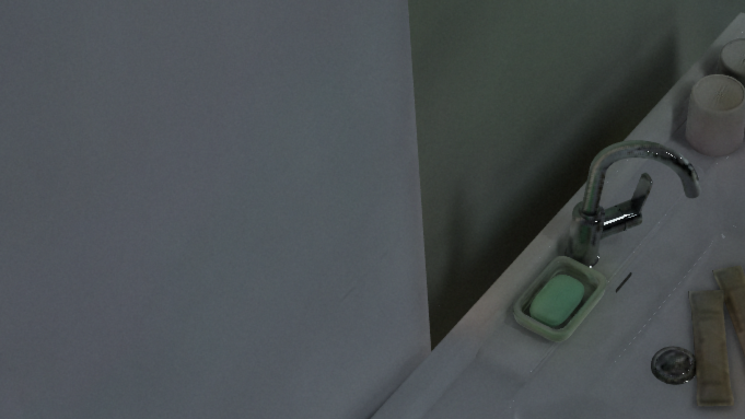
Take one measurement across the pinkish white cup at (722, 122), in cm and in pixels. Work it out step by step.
Actual span ≈ 11.6 cm
Endpoints: (693, 86), (740, 145)
Span in the image = sqrt((740 - 693)^2 + (145 - 86)^2) = 75 px
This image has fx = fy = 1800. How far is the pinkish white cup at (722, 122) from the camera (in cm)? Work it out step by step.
Distance = focal length * actual span / span in the image = 1800 * 11.6 / 75 = 278.4 cm
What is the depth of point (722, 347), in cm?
256.9
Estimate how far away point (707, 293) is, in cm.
263.1
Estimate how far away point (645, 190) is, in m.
2.422
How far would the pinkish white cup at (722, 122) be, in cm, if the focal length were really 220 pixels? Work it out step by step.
Distance = focal length * actual span / span in the image = 220 * 11.6 / 75 = 34.0 cm
